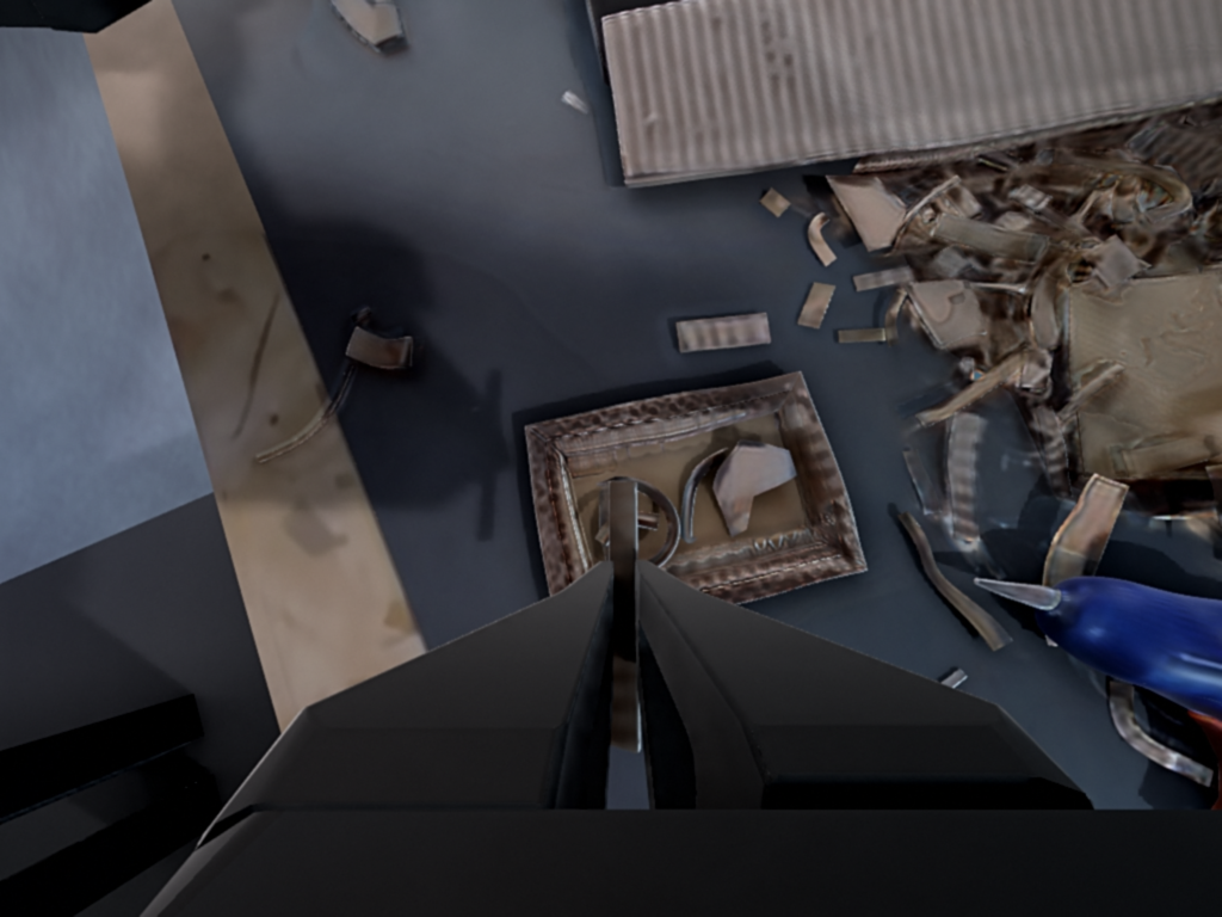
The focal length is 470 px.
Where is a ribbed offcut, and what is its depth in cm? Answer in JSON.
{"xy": [732, 328], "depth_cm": 17.1}
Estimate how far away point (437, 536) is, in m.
0.157
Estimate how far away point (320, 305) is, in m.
0.177
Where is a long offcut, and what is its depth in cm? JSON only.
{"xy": [987, 631], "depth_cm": 14.5}
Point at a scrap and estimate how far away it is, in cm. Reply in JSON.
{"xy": [365, 348], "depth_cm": 16.5}
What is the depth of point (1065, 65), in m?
0.175
